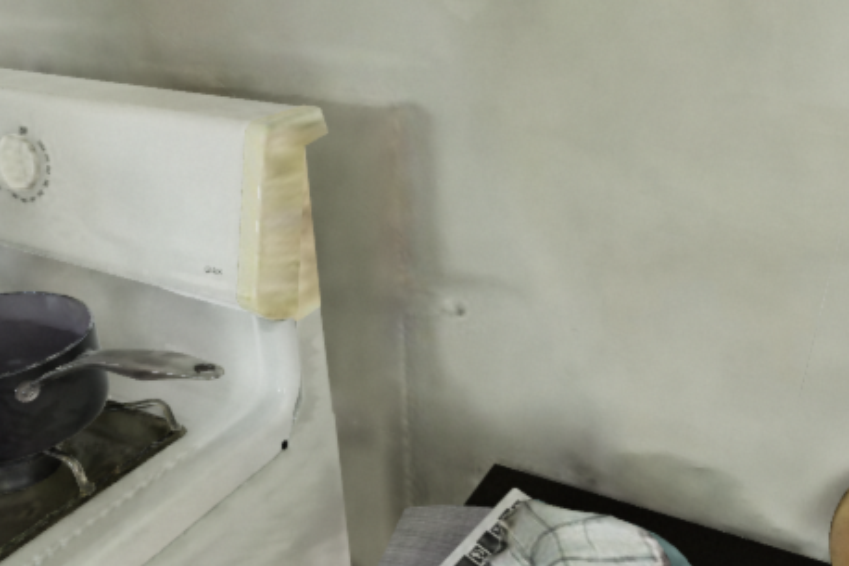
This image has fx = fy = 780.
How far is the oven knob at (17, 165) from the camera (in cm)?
72.4
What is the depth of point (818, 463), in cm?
78.3
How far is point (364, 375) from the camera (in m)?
1.003
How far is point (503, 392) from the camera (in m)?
0.917
